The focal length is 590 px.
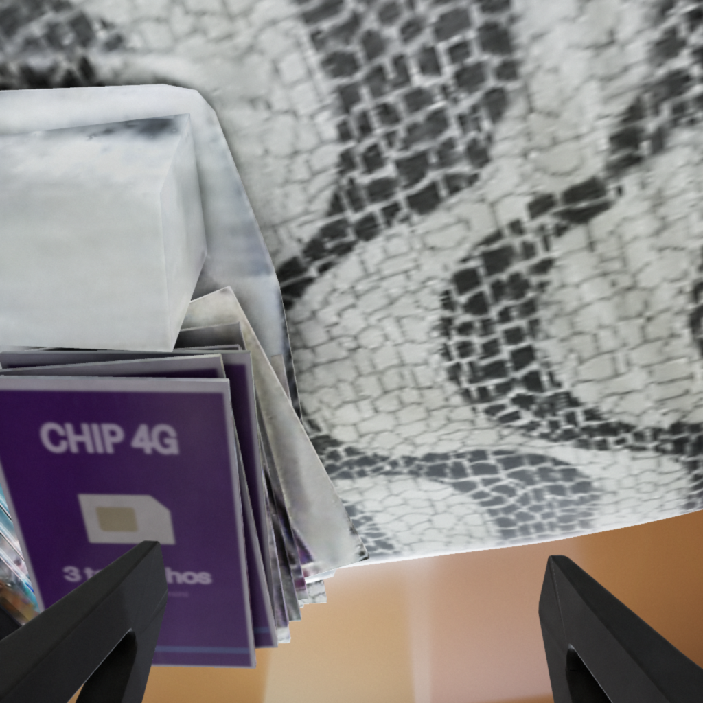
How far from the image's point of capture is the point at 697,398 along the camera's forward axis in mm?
157

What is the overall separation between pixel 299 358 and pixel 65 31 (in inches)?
3.71

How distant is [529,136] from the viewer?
12.9cm

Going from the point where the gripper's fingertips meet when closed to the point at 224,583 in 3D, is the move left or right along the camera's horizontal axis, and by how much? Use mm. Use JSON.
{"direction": "left", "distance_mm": 33}

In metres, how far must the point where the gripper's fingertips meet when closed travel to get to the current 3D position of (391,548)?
0.114

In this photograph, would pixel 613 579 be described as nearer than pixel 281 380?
No

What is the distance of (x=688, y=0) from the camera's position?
0.374 ft

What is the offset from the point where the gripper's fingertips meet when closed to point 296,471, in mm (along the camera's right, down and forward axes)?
(-15, -8, 54)

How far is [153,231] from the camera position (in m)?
0.115

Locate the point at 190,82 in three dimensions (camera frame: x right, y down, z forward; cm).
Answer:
(-3.6, -5.9, 13.0)

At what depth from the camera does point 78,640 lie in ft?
0.254

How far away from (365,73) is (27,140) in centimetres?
7.3

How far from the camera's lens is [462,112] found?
12.8cm

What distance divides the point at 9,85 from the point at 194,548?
4.60 inches

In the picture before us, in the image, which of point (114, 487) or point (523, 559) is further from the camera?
point (523, 559)

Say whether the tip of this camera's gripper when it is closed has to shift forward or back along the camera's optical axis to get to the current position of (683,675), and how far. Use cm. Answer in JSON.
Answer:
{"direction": "back", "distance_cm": 3.9}

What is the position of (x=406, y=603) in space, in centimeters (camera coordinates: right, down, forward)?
(16.6, 76.6, 178.5)

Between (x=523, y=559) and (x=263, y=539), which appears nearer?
(x=263, y=539)

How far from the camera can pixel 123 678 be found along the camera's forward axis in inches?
3.66

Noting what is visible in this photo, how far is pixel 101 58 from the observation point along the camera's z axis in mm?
128

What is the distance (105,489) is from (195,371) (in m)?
0.039

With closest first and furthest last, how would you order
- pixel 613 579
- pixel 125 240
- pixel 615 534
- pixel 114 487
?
pixel 125 240 → pixel 114 487 → pixel 615 534 → pixel 613 579

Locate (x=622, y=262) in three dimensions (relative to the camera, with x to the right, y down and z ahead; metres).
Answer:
(0.065, -0.021, 0.141)

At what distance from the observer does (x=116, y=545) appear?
147 mm

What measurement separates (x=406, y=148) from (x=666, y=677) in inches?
4.29

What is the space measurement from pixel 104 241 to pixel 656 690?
0.374 ft

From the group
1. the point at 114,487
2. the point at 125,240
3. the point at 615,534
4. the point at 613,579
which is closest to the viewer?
the point at 125,240
